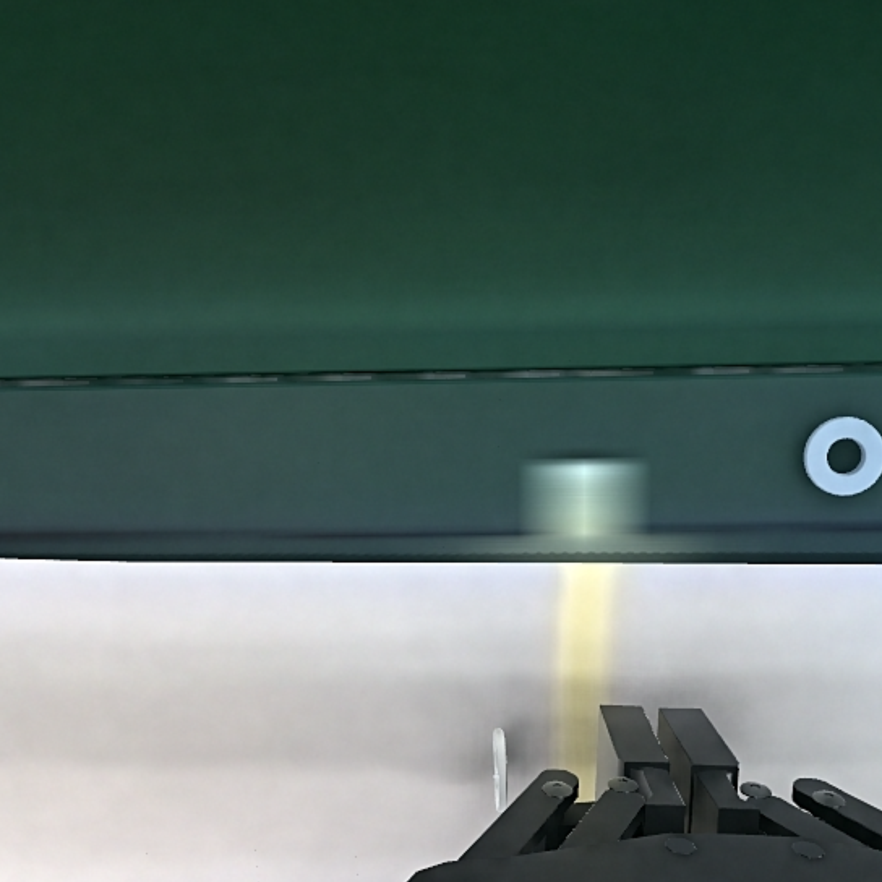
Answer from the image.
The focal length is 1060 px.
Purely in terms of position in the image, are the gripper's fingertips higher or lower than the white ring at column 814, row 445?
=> Lower
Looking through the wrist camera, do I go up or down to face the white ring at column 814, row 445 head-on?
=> up
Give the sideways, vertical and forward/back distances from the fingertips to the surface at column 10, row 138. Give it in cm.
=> left 11.5, then up 10.7, then forward 2.2
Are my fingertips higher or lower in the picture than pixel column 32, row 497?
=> Lower
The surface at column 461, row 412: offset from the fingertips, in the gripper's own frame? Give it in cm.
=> left 3.2, then up 5.8, then forward 1.3
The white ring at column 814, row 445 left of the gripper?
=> No
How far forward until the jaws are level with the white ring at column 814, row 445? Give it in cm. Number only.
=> 1.0
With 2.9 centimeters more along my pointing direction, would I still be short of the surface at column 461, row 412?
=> No
